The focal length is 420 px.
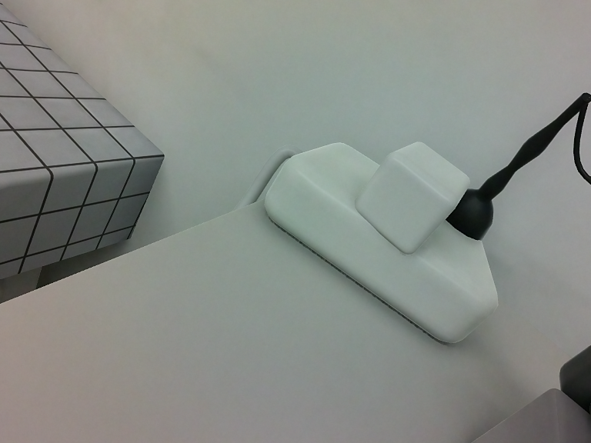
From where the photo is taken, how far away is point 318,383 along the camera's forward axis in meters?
0.15

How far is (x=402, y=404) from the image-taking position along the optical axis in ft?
0.54

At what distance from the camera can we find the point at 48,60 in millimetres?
443

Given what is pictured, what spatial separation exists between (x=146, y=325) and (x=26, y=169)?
0.24m

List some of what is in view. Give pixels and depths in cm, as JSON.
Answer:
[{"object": "white power strip", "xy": [439, 258], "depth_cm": 19.8}]

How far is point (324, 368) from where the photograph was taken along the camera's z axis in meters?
0.16

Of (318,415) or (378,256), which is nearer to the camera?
(318,415)

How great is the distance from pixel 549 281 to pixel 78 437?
0.924 feet

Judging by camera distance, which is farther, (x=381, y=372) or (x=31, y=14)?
(x=31, y=14)

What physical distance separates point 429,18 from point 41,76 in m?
0.36

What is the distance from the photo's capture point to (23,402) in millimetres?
101

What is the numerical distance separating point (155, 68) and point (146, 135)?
0.07 meters

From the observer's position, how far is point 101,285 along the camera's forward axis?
5.39 inches

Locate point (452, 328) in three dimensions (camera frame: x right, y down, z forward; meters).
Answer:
(0.075, 0.051, 0.201)

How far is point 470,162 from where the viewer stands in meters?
0.28

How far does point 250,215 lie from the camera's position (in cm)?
21.3

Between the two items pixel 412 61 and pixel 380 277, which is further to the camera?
pixel 412 61

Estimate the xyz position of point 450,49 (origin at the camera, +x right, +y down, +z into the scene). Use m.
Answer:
(0.100, -0.111, 0.275)
